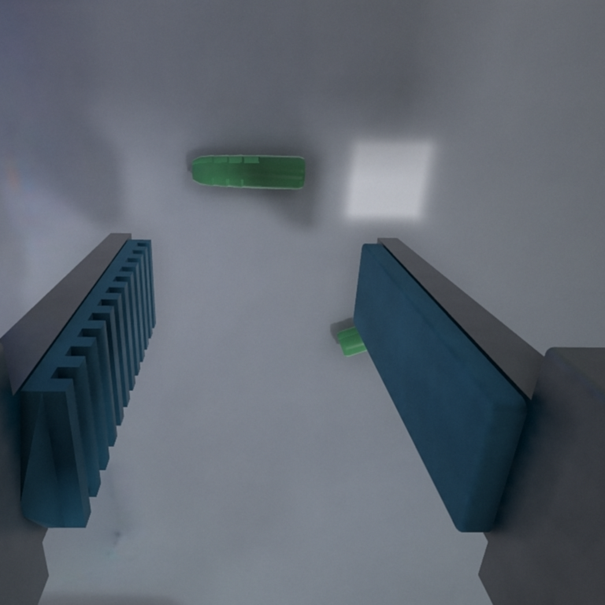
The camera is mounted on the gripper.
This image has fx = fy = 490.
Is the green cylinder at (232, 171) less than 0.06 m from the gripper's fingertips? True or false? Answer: True
